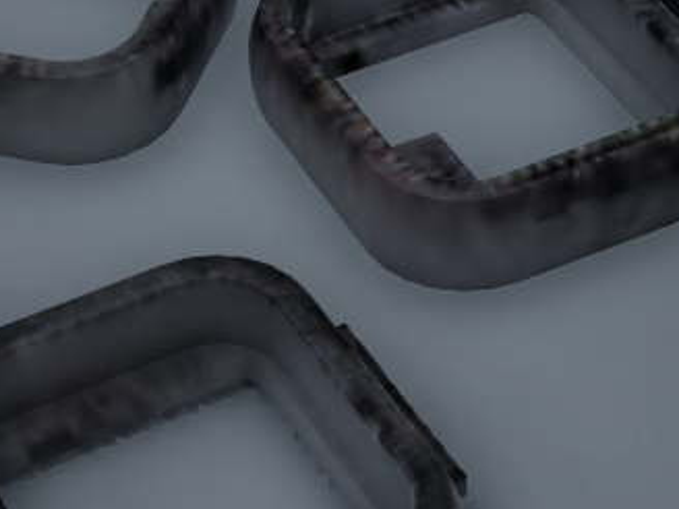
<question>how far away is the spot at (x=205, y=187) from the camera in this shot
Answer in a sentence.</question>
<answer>The distance from the camera to the spot at (x=205, y=187) is 285 mm.</answer>
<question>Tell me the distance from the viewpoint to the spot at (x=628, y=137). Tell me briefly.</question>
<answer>The camera depth at the spot at (x=628, y=137) is 269 mm.</answer>
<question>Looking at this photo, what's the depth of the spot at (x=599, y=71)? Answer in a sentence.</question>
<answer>From the viewpoint of this photo, the spot at (x=599, y=71) is 294 mm away.</answer>
